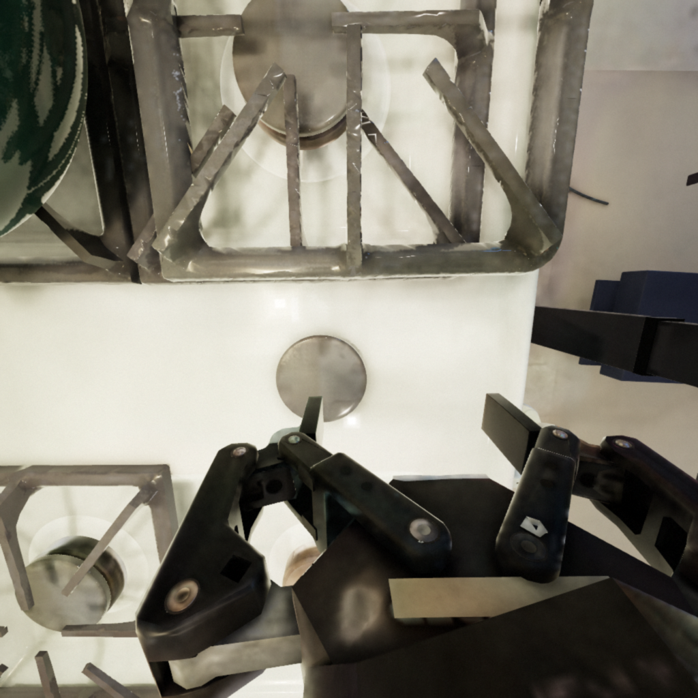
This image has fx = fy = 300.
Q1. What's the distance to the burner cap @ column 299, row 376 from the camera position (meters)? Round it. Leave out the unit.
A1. 0.21

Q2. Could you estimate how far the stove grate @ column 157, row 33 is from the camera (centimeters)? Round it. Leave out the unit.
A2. 15

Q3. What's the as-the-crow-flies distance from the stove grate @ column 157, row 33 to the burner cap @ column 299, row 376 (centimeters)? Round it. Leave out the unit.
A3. 20

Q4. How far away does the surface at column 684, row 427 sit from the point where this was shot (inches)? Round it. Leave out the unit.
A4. 49

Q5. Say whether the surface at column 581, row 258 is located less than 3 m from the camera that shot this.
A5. Yes

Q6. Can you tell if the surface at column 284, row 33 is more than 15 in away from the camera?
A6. No

